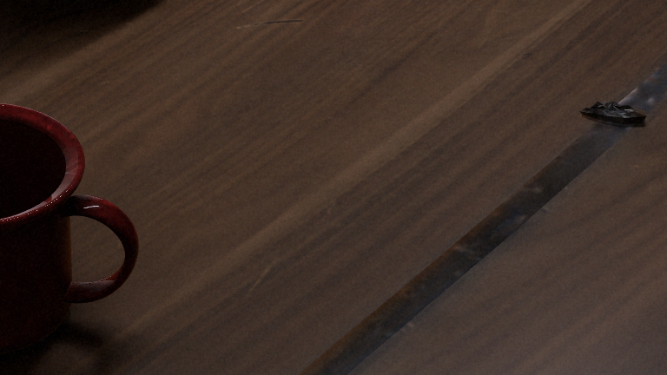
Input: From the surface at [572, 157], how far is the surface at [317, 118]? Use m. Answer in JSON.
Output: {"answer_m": 0.135}
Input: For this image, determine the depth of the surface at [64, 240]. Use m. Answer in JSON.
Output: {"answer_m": 0.934}
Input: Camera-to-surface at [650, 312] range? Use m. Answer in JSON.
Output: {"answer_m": 0.987}
